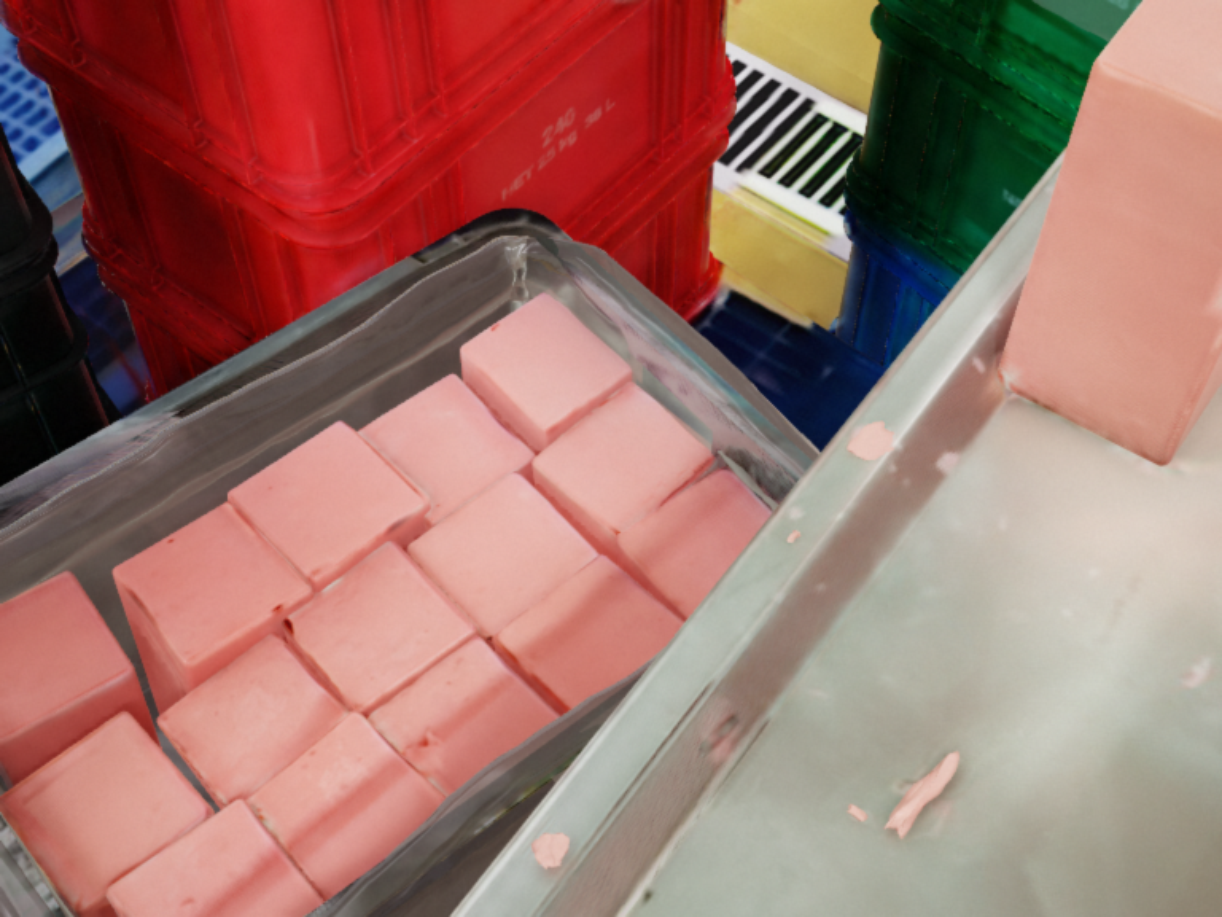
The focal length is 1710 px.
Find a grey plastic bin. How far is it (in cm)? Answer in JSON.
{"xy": [32, 491], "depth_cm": 102.0}
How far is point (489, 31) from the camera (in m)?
1.20
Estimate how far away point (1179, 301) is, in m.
0.74
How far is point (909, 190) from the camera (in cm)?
164.7
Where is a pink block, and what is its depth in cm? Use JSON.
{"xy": [336, 481], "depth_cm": 108.0}
